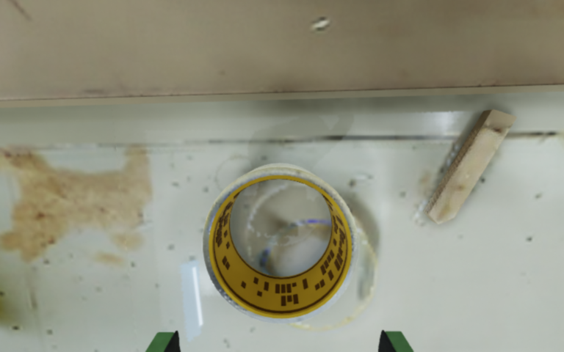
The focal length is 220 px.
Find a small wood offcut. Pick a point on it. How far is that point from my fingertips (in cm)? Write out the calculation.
Where the fingertips would meet: at (279, 326), depth ≈ 11.1 cm
Small wood offcut: at (474, 161), depth ≈ 14.8 cm
Forward = object depth - fingertip depth = 14.8 - 11.1 = 3.7 cm
Right of the fingertips ≈ 13.1 cm
Down from the fingertips ≈ -8.6 cm
Straight-line distance = √(forward² + right² + down²) = √(3.7² + 13.1² + (-8.6)²) = 16.1 cm
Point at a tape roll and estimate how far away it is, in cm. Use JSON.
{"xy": [324, 275], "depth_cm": 14.1}
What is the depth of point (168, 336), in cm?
9.2
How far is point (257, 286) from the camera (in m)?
0.145
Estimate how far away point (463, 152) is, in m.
0.150
